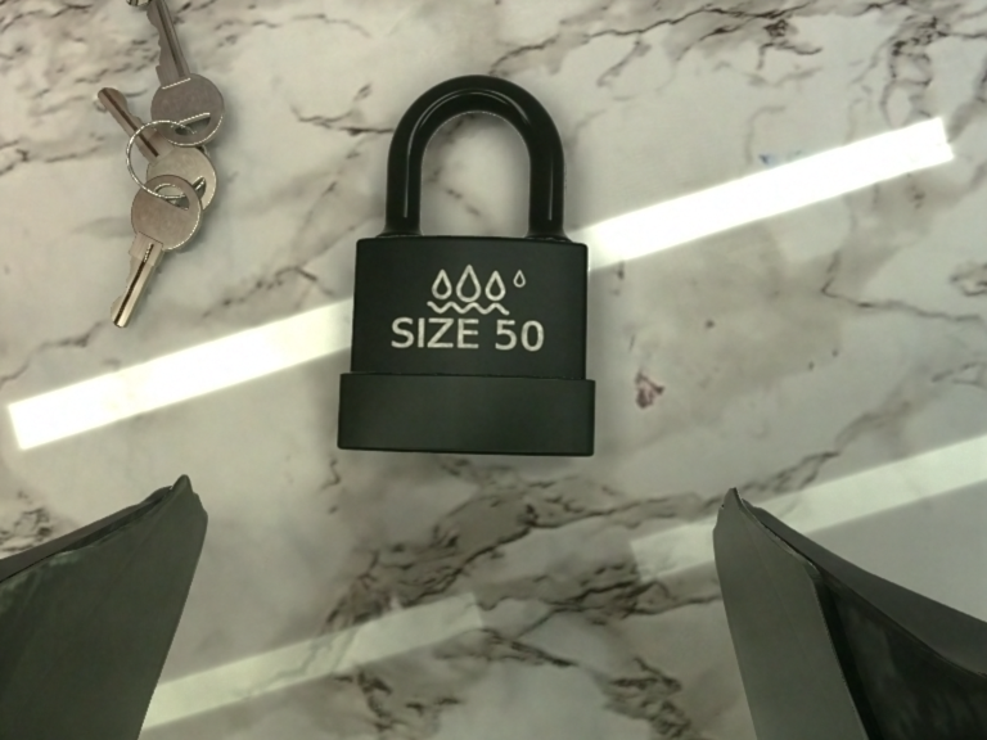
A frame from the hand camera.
Query: How distant is the black padlock at (447, 382) from the gripper fingertips?
(A) 4.5 centimeters (B) 3.1 centimeters
Result: B
Query: I need the approach-axis distance from the fingertips to the silver keys at (189, 102).
(A) 1.7 centimeters (B) 5.4 centimeters (C) 3.1 centimeters (D) 9.6 centimeters
Result: D
Query: Report the distance the spot at pixel (568, 310) lies ahead of the fingertips along the gripper's heading.
(A) 2.2 centimeters (B) 4.6 centimeters
Result: B
Query: Report the depth value at the spot at pixel (143, 375).
(A) 9.8 centimeters (B) 13.8 centimeters (C) 19.6 centimeters
Result: C
